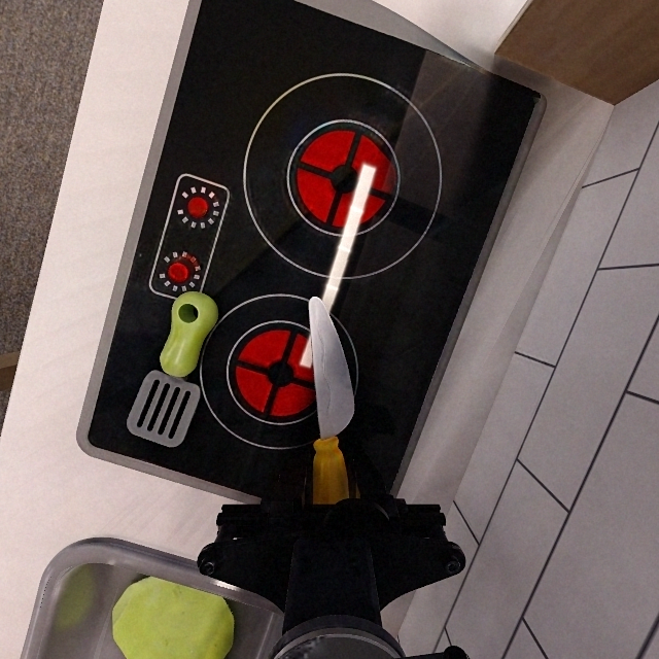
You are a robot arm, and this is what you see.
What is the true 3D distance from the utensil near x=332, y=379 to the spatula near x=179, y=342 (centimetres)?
8.1
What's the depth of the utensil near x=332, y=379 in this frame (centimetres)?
17.5
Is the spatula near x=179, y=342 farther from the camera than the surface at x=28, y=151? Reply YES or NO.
NO
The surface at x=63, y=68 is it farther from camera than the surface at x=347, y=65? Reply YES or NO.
YES
